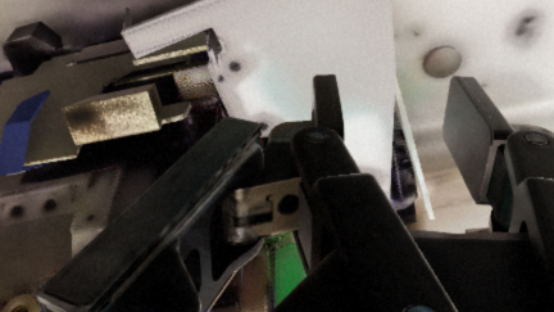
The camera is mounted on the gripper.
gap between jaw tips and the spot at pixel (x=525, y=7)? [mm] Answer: about 261 mm
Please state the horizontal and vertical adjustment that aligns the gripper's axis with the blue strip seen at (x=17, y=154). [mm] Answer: left by 177 mm and down by 78 mm
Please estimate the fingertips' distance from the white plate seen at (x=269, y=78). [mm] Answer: about 105 mm
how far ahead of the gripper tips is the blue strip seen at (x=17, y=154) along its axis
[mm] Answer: about 86 mm
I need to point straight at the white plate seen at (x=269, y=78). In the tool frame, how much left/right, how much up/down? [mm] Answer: left by 42 mm and down by 33 mm
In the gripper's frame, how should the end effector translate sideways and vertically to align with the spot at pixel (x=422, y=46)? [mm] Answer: right by 65 mm and down by 63 mm
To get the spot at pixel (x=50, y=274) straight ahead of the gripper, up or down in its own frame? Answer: down
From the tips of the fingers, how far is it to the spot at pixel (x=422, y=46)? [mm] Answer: about 241 mm
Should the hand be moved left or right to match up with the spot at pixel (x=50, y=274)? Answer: left
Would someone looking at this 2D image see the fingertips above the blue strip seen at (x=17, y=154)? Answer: yes
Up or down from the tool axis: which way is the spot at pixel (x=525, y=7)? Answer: down
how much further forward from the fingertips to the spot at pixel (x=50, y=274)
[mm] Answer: about 36 mm
